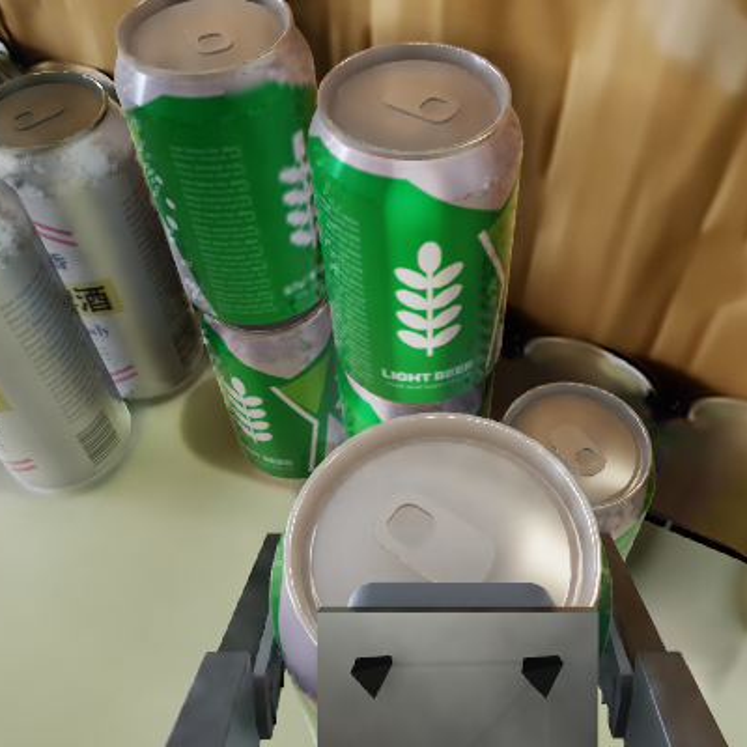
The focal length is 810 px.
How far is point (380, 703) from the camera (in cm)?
7.8
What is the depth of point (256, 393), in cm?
34.3
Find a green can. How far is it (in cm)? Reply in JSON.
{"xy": [424, 114], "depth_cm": 22.3}
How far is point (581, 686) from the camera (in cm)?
7.8
